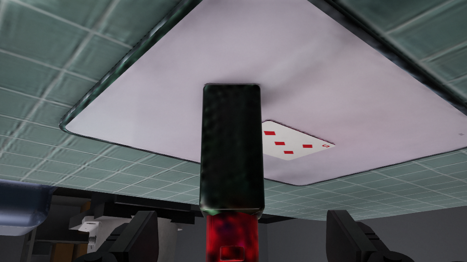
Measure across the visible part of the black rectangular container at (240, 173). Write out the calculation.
Physical size ≈ 3.5 cm
Edges: (200, 173), (263, 173)
Size in the image = 263 - 200 = 63 px
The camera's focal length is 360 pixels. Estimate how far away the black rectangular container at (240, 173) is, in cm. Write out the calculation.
Distance from the camera = focal length · physical size / size in the image = 360 · 3.5 / 63 = 20.0 cm
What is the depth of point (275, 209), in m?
0.645
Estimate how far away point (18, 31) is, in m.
0.181
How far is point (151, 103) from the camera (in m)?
0.244
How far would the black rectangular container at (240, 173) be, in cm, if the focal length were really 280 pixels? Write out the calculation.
Distance from the camera = focal length · physical size / size in the image = 280 · 3.5 / 63 = 15.6 cm
